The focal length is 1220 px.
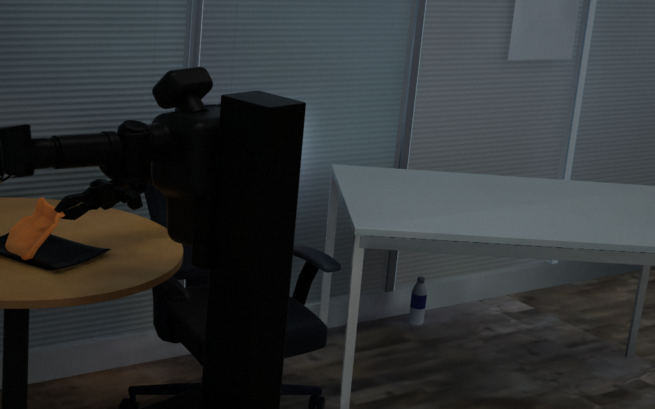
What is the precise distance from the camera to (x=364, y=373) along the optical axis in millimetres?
4863

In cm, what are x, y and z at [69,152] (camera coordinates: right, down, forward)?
(-64.6, -13.0, 305.7)

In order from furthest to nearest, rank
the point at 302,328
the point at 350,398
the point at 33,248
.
1. the point at 350,398
2. the point at 302,328
3. the point at 33,248

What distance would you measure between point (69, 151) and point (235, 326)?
65.2 cm

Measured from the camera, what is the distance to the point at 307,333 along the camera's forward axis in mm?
4084

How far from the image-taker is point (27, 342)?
3.842 meters

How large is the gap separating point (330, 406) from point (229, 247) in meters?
1.454

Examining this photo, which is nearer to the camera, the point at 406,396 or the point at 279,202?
the point at 279,202

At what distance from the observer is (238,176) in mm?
3194

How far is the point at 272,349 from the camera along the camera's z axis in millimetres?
3337

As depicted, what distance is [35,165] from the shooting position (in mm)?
3033

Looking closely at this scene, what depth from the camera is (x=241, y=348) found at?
328.5 centimetres

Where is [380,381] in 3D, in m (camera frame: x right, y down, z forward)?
(0.207, 0.695, 4.804)

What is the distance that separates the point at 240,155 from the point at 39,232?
2.583ft

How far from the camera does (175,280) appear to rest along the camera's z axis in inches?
157.01

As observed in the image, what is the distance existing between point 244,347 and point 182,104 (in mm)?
688

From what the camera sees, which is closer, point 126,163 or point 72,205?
point 126,163

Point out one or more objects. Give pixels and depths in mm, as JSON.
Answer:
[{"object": "orange cloth", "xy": [42, 220], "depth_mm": 3642}, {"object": "black drawstring bag", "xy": [50, 259], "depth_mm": 3599}]
